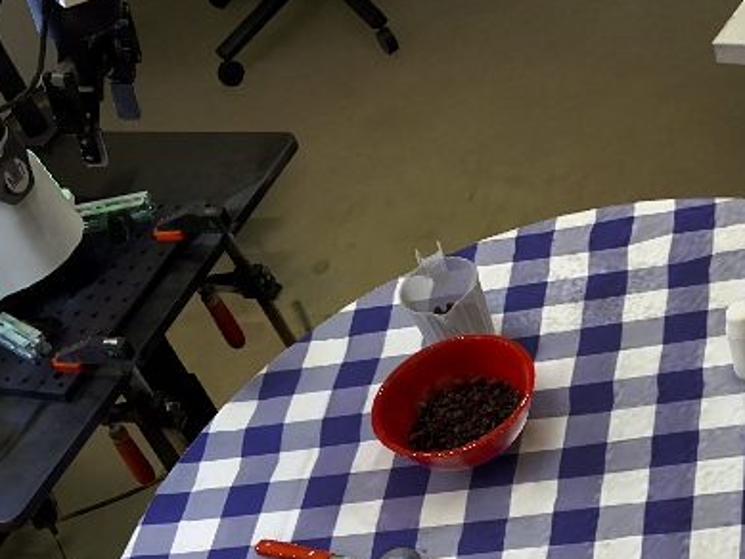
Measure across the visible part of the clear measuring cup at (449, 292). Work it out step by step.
Real size ≈ 8.1 cm
Opposite edges: (402, 306), (480, 284)
Size in pixels = √((480 - 402)² + (306 - 284)²) = 81 px
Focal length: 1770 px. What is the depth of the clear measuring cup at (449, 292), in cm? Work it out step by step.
Depth = focal length · real size / size in pixels = 1770 · 8.1 / 81 = 177.0 cm
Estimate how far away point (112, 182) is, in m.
2.103
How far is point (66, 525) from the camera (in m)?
2.974
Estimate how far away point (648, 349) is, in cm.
170.8
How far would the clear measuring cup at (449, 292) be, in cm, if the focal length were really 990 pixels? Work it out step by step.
Depth = focal length · real size / size in pixels = 990 · 8.1 / 81 = 99.0 cm
